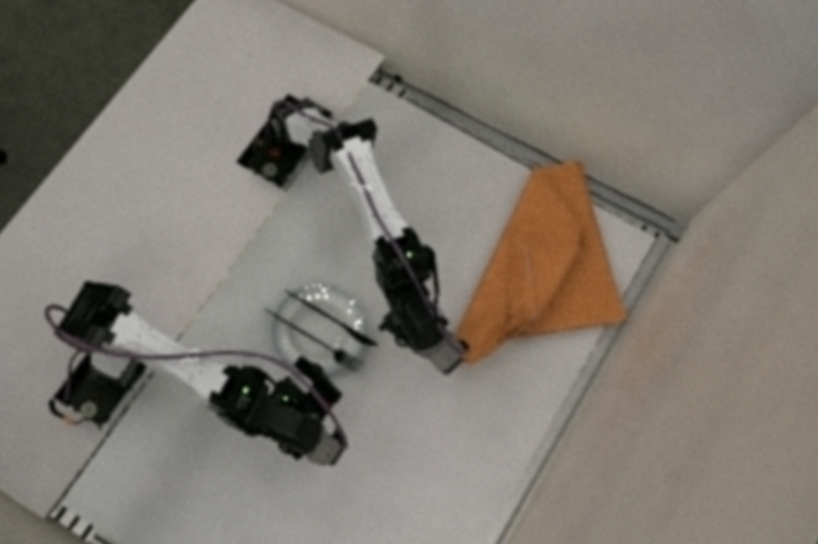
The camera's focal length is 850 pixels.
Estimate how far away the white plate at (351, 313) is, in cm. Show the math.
Real span ≈ 15.2 cm
Opposite edges: (274, 318), (350, 334)
Apparent span = √((350 - 274)² + (334 - 318)²) = 78 px
Depth = focal length × real span / apparent span = 850 × 15.2 / 78 = 165.6 cm
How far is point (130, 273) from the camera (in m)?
1.70
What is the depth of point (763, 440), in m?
0.77
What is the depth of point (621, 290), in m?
1.72
